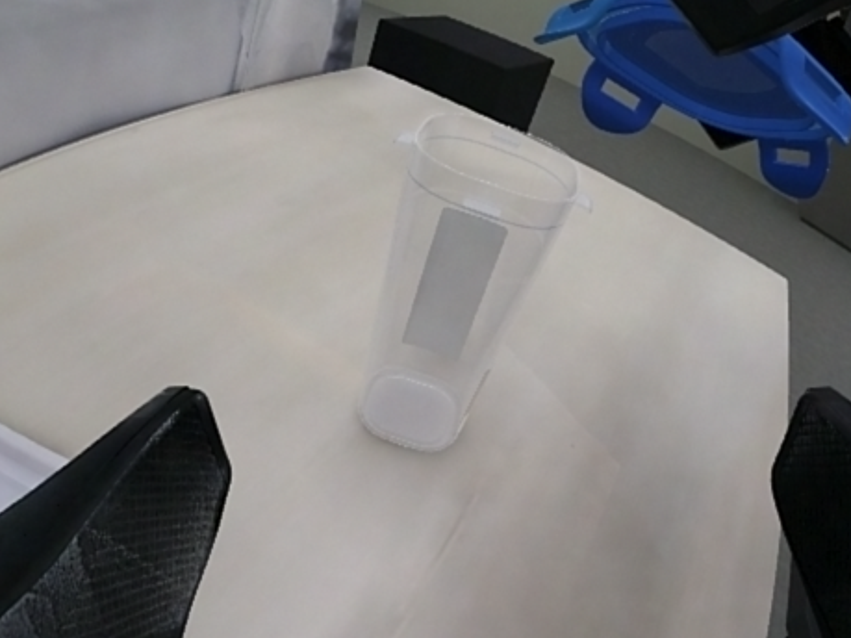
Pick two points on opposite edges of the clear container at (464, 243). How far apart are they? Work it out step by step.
Real size ≈ 16.2 cm
Edge pixels: (458, 431), (499, 124)
Size in pixels = sqrt((499 - 458)^2 + (431 - 124)^2) = 310 px
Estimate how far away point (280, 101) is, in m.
0.634
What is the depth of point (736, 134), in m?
0.201
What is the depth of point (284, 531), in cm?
26.0
